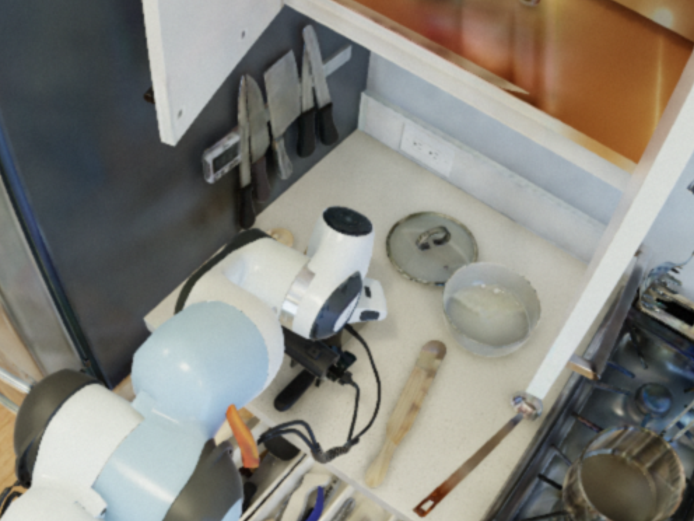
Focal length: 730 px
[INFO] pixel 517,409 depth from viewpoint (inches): 48
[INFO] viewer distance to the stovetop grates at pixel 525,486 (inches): 43
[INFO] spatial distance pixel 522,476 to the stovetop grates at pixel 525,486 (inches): 1
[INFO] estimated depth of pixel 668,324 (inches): 50
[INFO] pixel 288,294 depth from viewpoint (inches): 36
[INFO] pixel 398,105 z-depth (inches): 58
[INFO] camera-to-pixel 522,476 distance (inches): 44
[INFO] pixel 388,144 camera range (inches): 61
